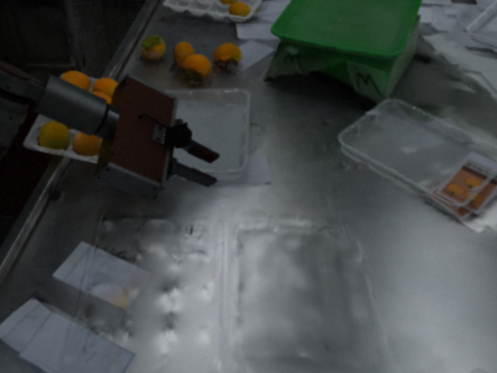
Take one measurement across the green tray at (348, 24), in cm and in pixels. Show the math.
Real size ≈ 22.2 cm
Opposite edges: (288, 3), (413, 25)
Size in pixels = √((413 − 288)² + (25 − 3)²) = 127 px
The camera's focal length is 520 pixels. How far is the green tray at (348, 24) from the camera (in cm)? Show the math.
Depth = focal length × real size ÷ size in pixels = 520 × 22.2 ÷ 127 = 90.9 cm
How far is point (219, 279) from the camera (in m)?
0.660
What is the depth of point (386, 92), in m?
0.878
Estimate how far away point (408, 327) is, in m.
0.603
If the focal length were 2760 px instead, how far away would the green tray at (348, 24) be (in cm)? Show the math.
Depth = focal length × real size ÷ size in pixels = 2760 × 22.2 ÷ 127 = 482.5 cm
